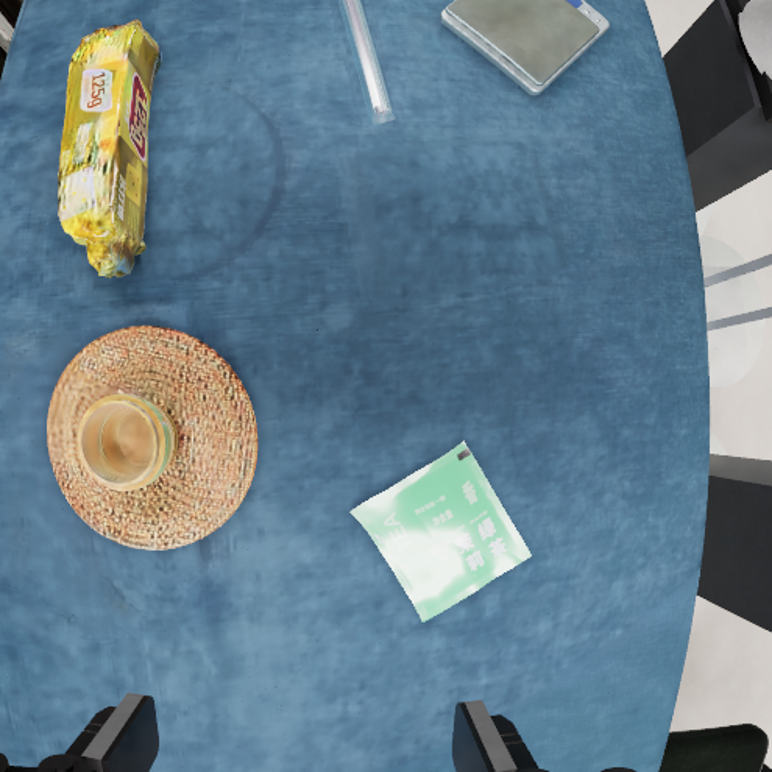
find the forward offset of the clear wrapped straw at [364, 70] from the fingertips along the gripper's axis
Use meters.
0.210 m
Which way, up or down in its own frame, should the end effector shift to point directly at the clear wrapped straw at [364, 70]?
up
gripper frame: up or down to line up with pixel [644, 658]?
down
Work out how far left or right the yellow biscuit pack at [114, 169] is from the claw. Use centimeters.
13.6 cm to the left
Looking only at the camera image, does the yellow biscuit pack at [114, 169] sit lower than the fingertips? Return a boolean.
false
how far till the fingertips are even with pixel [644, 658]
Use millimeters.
220 mm
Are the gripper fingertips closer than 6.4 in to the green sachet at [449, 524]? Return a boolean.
false
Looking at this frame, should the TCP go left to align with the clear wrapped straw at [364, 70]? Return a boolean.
false
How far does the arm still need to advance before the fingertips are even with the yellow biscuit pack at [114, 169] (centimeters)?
17.3 cm
